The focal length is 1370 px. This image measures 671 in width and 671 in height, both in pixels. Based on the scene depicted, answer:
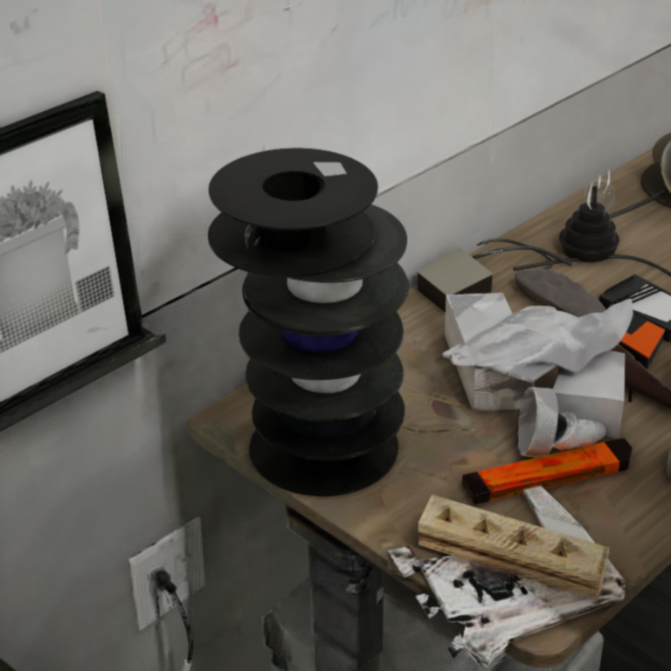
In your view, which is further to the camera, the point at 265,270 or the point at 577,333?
the point at 577,333

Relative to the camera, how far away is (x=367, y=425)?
1771 millimetres

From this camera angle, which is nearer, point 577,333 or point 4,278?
point 4,278

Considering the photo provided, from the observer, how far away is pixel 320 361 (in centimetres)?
166.2

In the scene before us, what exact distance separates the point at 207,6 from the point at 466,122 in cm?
59.7

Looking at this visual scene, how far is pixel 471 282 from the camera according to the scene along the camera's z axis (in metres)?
2.13

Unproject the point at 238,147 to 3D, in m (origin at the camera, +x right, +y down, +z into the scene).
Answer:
(-0.127, -0.245, 1.779)

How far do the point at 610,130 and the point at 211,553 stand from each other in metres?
1.04

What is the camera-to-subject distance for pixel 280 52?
176.5 cm

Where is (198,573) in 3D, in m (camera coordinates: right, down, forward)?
(-0.208, 0.363, 2.080)

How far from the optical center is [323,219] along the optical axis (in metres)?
1.54

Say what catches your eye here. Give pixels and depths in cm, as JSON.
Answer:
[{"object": "wooden block", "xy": [518, 551], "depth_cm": 161.9}, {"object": "filament spool", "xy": [301, 308], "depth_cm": 163.2}, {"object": "crumpled packaging", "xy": [501, 610], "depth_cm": 159.5}, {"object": "white plastic bag", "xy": [549, 337], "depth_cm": 190.2}]

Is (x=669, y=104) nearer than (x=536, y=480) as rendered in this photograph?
No

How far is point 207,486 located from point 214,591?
0.706 ft

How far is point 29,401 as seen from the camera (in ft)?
5.37

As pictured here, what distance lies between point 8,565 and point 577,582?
734 millimetres

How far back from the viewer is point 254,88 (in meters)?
1.76

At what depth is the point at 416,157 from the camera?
2.06 metres
